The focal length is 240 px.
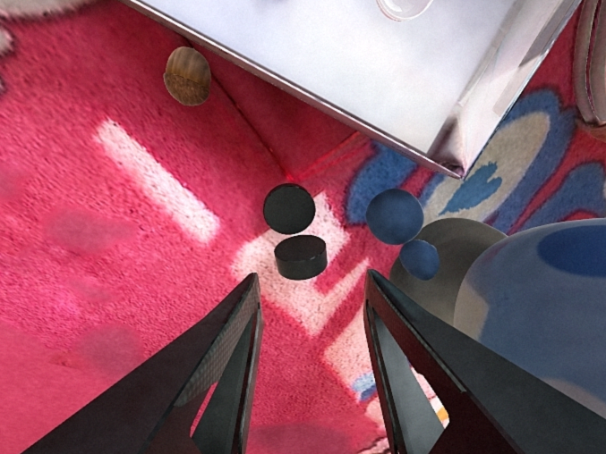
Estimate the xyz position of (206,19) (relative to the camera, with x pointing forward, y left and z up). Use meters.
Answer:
(0.103, 0.042, 0.092)

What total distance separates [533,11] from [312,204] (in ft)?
0.487

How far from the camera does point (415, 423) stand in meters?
0.072

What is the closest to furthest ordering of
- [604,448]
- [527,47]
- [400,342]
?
[604,448]
[400,342]
[527,47]

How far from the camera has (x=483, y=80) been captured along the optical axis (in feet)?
0.411

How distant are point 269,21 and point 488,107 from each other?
0.388 feet

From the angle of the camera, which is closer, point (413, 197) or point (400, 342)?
point (400, 342)

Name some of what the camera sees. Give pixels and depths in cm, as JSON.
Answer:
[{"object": "brown acorn", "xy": [182, 82], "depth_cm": 9.9}, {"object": "black cap", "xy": [300, 251], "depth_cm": 13.7}]

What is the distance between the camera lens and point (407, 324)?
6.1 centimetres

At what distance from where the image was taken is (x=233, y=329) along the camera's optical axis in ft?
0.219

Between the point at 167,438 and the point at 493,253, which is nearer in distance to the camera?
the point at 167,438

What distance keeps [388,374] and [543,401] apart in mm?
48

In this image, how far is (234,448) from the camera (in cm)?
7.3

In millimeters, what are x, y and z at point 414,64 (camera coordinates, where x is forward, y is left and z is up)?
(121, -61, 88)

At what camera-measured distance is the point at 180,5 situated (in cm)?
10.0

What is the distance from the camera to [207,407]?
0.254 ft

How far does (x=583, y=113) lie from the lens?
0.140 m

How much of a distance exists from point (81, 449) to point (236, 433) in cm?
5.2
